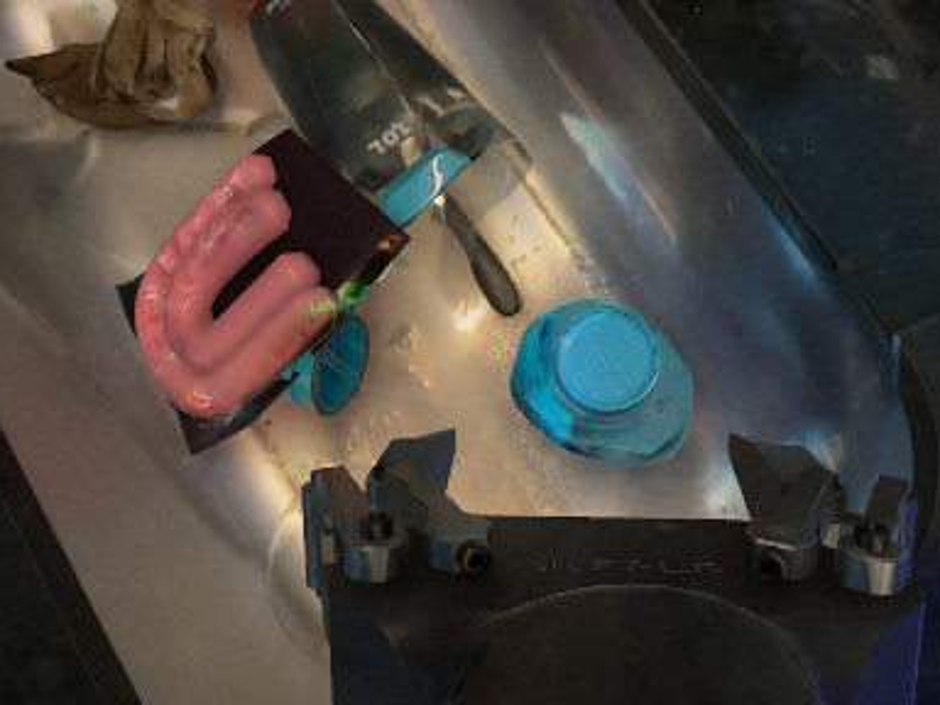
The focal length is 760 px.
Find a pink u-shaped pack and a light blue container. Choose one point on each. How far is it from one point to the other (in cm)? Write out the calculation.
Pink u-shaped pack: at (216, 299), depth ≈ 42.7 cm
Light blue container: at (569, 368), depth ≈ 35.1 cm
Gap in the image plane ≈ 19.7 cm
Depth gap = 42.7 − 35.1 = 7.6 cm
Total distance = √(gap in the image plane² + depth gap²) = √(19.7² + 7.6²) = 21.1 cm
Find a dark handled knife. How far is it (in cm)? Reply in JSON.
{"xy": [505, 304], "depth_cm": 45.1}
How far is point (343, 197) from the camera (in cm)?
39.5
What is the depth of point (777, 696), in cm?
7.6
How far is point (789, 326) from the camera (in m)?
0.386
